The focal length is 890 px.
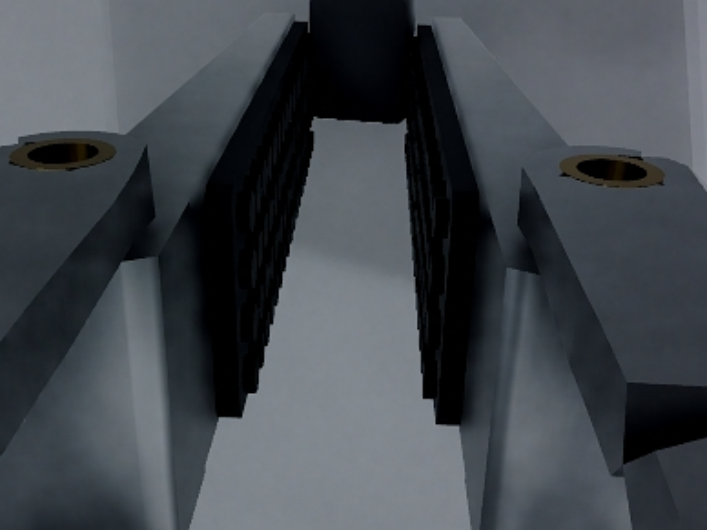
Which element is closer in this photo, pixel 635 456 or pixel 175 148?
pixel 635 456

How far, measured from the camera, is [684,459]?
1.05 inches

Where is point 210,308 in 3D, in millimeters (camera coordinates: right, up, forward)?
(-11, -3, 68)

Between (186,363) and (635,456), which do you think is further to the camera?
(186,363)

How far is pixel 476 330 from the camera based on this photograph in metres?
0.063

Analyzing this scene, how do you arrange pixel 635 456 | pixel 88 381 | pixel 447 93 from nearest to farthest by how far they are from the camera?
pixel 635 456 < pixel 88 381 < pixel 447 93

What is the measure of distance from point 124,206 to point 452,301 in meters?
0.028

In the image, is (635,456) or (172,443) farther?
(172,443)

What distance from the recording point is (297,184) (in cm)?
11.2

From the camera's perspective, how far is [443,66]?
0.102 metres

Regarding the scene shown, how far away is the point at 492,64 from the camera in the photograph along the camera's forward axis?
0.100m

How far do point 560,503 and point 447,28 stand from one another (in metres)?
0.081

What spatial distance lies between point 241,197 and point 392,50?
0.214 feet

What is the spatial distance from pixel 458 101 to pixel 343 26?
45 mm

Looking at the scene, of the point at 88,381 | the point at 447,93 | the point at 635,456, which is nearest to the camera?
the point at 635,456

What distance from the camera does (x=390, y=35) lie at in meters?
0.124

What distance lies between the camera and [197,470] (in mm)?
65

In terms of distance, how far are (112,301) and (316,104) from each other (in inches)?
3.32

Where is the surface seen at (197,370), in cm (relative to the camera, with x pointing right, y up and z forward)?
(-1.1, -0.8, 6.3)

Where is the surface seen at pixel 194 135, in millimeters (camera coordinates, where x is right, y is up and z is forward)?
(-13, 11, 72)

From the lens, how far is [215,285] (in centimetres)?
6.7

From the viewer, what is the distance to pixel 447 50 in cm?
10.7
